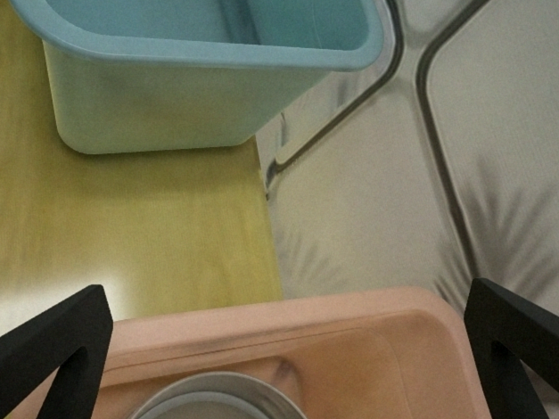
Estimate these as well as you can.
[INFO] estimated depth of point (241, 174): 17.1 inches
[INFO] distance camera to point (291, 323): 8.3 inches
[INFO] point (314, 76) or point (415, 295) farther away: Point (314, 76)
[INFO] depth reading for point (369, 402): 12.2 inches
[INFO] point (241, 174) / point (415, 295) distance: 9.1 inches
